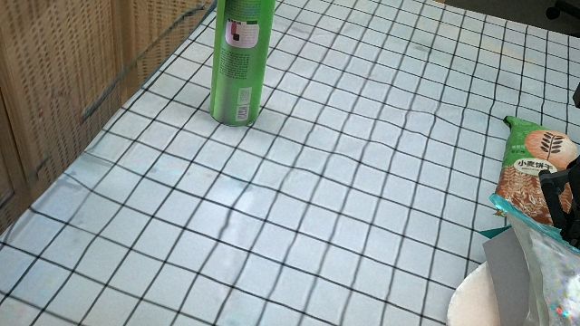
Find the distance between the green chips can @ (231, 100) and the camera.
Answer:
approximately 74.9 cm
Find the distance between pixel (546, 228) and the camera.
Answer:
approximately 62.8 cm
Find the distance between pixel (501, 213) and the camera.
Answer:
approximately 73.1 cm
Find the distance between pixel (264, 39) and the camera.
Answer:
approximately 69.9 cm
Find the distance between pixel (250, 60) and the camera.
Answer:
approximately 70.9 cm
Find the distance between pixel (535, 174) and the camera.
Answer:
approximately 75.5 cm
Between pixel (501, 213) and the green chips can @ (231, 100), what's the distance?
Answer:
approximately 36.6 cm
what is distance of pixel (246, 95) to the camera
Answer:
approximately 74.7 cm
